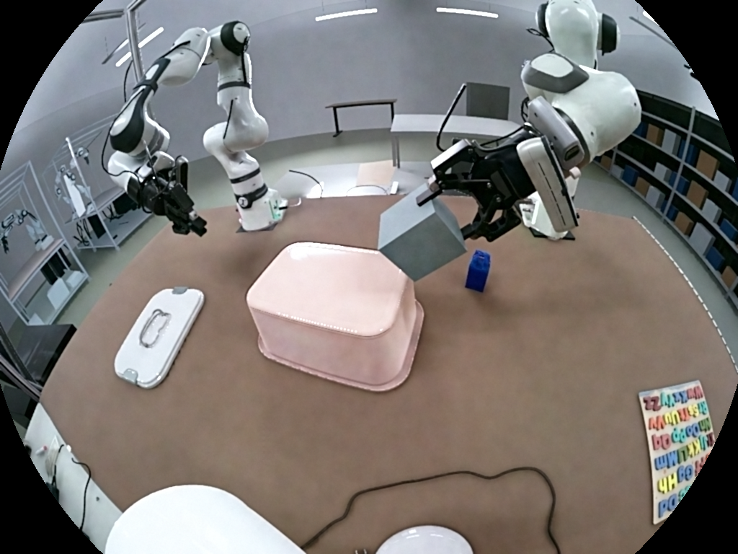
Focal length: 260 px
Tell me the distance from the camera to the grey block at (x=403, y=232).
1) 16.7 cm
2) 32.0 cm
2) 32.0 cm
What's the spatial distance between the colourful alphabet puzzle board at (x=640, y=397) and the pink bin at (x=334, y=337)?
1) 33.4 cm
2) 17.5 cm
3) 9.2 cm
4) 63.7 cm
4) 63.7 cm
Which is at a greater distance from the camera, pixel (x=527, y=231) or the colourful alphabet puzzle board at (x=640, y=397)?
1) the colourful alphabet puzzle board at (x=640, y=397)
2) pixel (x=527, y=231)
2) pixel (x=527, y=231)
i need the depth for the pink bin at (x=334, y=337)
1) 38.0 cm
2) 69.2 cm
1) 38.0 cm
Report the depth value at the white lid at (x=161, y=342).
1) 30.9 cm
2) 51.2 cm
3) 18.6 cm
2) 51.2 cm
What's the depth to pixel (x=242, y=283)?
1) 243.7 cm
2) 67.8 cm
3) 128.5 cm
4) 462.2 cm
2) 67.8 cm
Check: pixel (x=460, y=153) nearer than 45 cm to camera?
1) Yes
2) No
1) Yes
